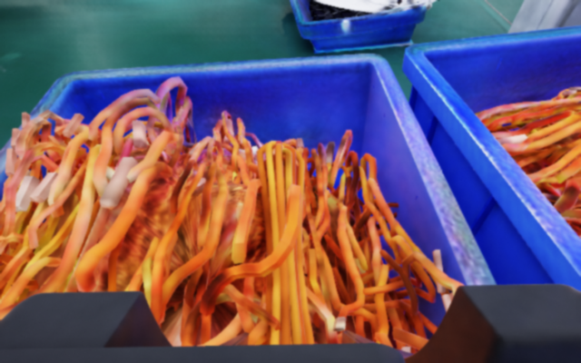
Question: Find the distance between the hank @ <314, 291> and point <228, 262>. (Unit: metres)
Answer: About 0.050 m apart.

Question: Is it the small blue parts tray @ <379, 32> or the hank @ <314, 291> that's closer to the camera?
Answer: The hank is in front.

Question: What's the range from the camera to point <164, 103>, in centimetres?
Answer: Point <164, 103> sits about 25.8 cm away.

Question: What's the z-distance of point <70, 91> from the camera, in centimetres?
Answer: 30.3 cm.

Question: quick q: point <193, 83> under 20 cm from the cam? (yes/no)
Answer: no

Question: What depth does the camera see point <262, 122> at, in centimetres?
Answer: About 35.3 cm from the camera.

